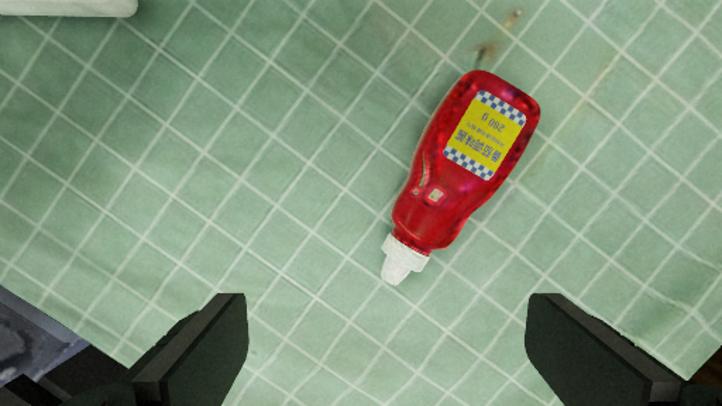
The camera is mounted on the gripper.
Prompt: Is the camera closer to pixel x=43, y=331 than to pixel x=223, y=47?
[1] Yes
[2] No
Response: 2

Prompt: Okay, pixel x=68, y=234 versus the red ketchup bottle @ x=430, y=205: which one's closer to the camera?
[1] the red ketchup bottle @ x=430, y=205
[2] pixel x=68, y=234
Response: 1

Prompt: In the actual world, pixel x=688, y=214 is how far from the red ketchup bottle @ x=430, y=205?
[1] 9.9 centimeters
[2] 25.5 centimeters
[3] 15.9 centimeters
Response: 2

